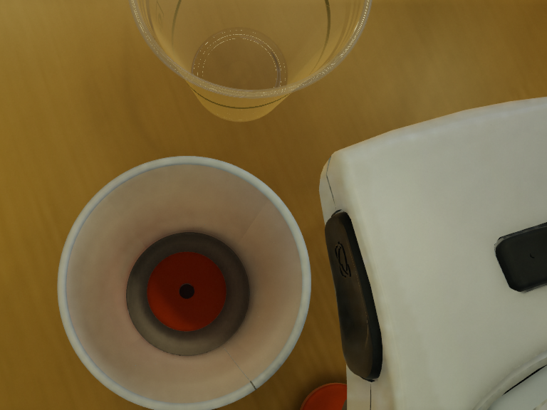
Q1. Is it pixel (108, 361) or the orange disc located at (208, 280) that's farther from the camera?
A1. the orange disc located at (208, 280)

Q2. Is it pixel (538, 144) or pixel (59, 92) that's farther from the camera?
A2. pixel (59, 92)

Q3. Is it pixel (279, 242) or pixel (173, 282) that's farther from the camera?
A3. pixel (173, 282)

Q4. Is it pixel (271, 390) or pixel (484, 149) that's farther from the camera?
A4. pixel (271, 390)

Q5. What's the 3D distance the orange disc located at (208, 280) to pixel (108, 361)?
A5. 89 millimeters

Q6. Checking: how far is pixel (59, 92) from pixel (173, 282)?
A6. 119 millimeters

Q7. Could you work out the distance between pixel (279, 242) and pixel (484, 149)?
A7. 147 millimeters

